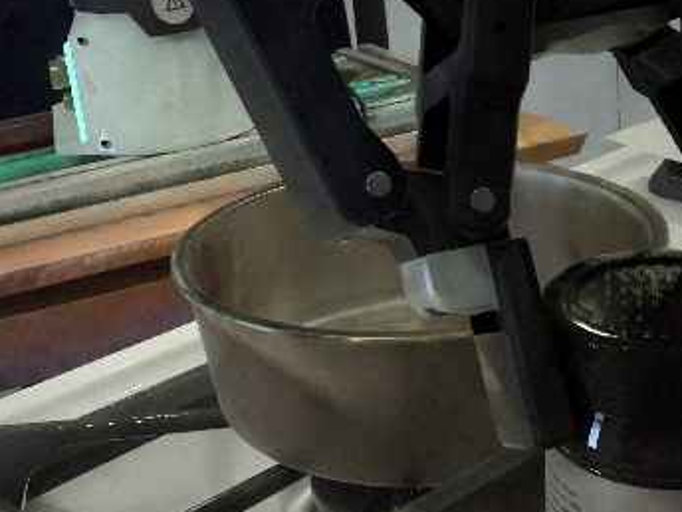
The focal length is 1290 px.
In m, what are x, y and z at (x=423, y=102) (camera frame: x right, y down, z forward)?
(0.016, -0.030, 0.249)

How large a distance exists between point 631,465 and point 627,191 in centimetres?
23.7

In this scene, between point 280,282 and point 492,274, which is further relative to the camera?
point 280,282

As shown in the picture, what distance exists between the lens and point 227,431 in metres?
0.513

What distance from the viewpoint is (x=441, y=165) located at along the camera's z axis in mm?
248

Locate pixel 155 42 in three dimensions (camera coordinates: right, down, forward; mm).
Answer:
(-136, -156, 947)

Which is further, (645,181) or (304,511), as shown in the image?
(645,181)

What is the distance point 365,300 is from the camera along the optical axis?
509 mm

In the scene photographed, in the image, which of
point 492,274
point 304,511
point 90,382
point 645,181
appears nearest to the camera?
point 492,274

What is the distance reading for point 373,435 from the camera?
0.375 metres

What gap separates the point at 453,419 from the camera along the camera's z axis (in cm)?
37.0

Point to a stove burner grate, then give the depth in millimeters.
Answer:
(14, 469), 445 millimeters

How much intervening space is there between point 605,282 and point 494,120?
0.129ft

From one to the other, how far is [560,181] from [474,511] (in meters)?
0.205

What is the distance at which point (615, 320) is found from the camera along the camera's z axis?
0.746 feet

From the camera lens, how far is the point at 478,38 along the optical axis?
0.224 m

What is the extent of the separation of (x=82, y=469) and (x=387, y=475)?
5.77 inches

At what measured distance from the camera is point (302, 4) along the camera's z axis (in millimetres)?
221
